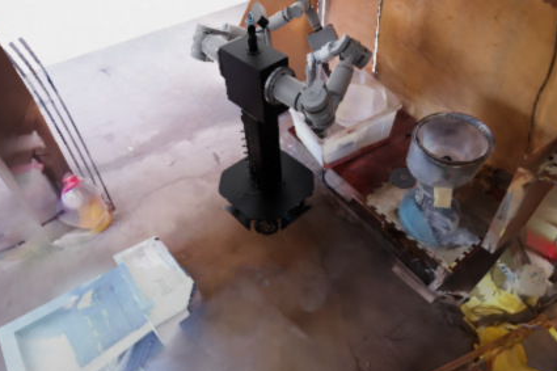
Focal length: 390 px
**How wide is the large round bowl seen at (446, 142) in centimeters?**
19 centimetres.

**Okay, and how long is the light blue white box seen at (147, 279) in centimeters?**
44 centimetres.

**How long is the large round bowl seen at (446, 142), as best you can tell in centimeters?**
28 centimetres.

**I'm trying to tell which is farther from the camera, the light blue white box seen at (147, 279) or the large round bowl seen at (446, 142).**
The light blue white box.

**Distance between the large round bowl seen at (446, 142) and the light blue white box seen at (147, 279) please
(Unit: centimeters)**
163 centimetres.

